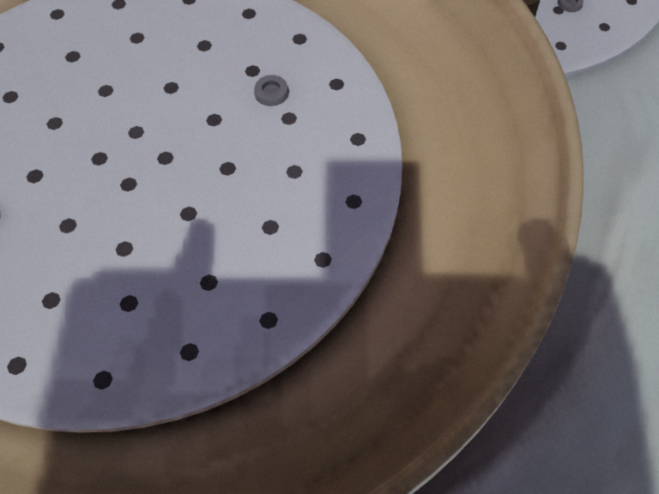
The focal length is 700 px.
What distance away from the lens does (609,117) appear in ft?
0.952

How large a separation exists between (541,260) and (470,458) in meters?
0.074

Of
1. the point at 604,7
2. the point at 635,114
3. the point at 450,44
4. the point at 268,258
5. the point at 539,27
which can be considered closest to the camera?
the point at 268,258

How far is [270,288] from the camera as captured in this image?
0.658ft

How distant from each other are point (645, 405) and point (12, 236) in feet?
0.686

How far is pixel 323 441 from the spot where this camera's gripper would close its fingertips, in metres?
0.125

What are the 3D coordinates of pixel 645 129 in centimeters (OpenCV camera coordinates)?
(13.2, -4.9, 28.7)

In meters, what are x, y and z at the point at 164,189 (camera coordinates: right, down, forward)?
(-0.050, -0.018, 0.218)

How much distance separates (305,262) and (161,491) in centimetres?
7.2

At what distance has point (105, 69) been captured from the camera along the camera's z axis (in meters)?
0.242

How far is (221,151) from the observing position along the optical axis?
0.224 meters

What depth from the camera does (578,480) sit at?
22.2 cm

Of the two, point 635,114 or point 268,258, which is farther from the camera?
point 635,114

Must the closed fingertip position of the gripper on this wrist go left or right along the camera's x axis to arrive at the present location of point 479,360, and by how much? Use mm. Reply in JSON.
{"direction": "right", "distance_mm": 37}

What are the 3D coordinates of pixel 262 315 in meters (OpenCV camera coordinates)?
(-0.018, 0.019, 0.197)

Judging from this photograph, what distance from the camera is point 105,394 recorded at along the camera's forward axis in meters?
0.188

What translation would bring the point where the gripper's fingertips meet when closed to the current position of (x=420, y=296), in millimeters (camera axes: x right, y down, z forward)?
(24, 8, 136)

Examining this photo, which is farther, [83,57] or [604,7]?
[604,7]

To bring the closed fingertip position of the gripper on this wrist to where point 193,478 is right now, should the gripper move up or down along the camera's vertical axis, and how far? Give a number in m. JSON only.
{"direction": "down", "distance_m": 0.054}

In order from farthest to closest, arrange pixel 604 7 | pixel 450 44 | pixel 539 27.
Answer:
1. pixel 604 7
2. pixel 450 44
3. pixel 539 27

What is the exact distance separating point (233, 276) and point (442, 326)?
0.202 ft

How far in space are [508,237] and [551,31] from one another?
14.3cm

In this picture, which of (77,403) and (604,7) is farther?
(604,7)

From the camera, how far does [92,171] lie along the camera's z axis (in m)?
0.222

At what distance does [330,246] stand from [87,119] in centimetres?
9.2

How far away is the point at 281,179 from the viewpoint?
0.218m

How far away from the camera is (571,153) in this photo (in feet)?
0.666
